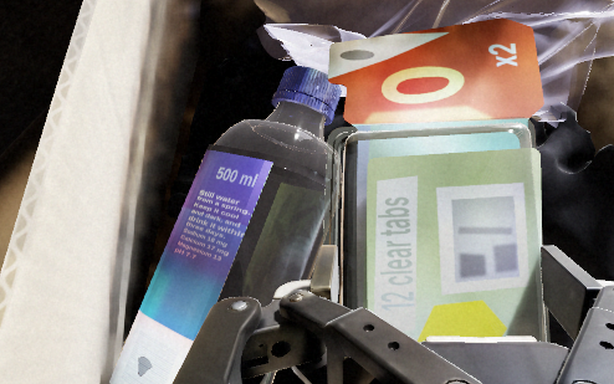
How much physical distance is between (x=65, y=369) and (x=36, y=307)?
0.05 m

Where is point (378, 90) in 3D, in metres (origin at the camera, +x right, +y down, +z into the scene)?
(0.038, -0.052, 0.188)

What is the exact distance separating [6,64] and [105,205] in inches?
39.81

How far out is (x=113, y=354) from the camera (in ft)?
0.75

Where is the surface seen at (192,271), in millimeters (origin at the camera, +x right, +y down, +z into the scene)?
(-48, 35, 172)

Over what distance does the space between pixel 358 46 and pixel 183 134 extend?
0.23 meters

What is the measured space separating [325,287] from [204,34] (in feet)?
1.09

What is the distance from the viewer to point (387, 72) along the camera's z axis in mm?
189

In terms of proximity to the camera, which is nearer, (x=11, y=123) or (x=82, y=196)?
(x=82, y=196)

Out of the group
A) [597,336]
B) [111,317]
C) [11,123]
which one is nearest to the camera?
[597,336]

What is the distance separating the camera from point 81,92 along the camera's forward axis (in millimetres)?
114

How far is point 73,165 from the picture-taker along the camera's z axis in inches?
4.62

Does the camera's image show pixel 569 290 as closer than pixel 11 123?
Yes

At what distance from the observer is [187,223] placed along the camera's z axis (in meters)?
0.18

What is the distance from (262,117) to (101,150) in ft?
0.70

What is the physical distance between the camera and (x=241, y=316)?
105mm

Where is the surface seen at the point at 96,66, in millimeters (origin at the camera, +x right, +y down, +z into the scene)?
(-60, -37, 125)

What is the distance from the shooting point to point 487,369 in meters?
0.08

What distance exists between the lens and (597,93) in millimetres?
268

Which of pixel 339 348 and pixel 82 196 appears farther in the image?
pixel 82 196

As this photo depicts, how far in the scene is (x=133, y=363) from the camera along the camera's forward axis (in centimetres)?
17.6

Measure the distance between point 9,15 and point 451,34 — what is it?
1161 millimetres

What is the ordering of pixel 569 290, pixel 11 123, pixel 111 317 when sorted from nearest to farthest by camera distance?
pixel 569 290
pixel 111 317
pixel 11 123
